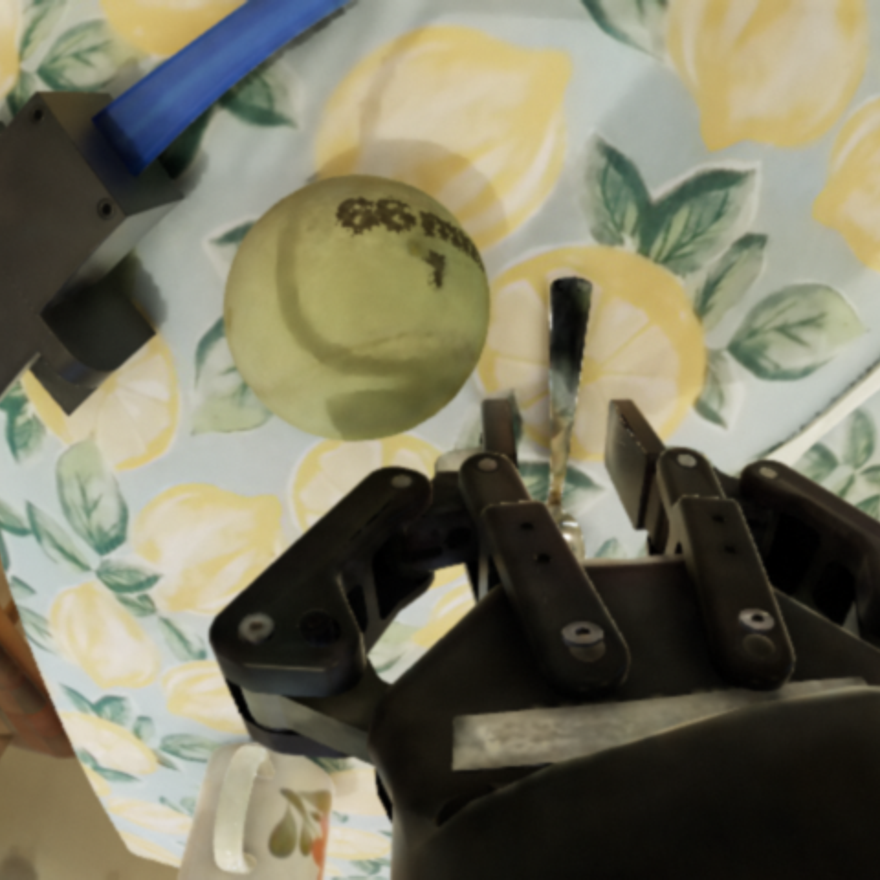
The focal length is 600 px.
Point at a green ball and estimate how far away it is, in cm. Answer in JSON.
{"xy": [352, 352], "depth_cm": 11.8}
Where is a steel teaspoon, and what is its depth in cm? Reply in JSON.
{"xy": [571, 347], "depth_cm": 18.6}
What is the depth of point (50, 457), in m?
0.207
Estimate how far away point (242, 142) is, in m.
0.154
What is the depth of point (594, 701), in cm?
7.2
